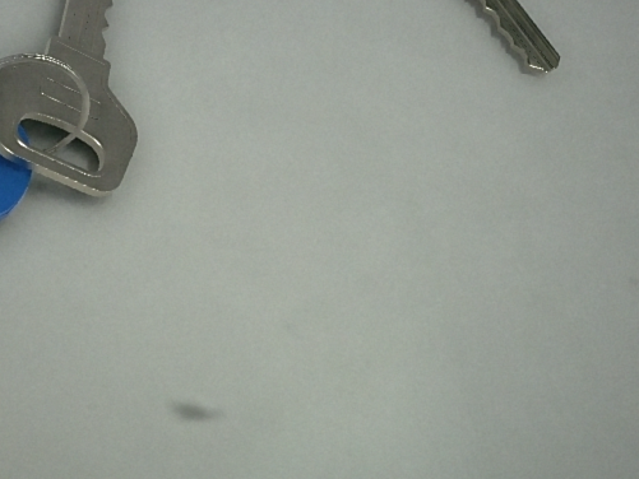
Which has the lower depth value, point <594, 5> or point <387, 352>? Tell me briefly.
Pretty sure it's point <387, 352>.
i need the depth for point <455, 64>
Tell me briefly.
The depth is 20.9 cm.
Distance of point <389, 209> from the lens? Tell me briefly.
18.6 cm or so.
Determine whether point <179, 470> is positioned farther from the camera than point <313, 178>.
No.
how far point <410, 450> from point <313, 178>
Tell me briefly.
It comes to 4.9 cm.
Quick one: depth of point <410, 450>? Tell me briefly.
Roughly 16.5 cm from the viewpoint.
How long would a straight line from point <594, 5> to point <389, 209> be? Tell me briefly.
Close to 8.1 cm.
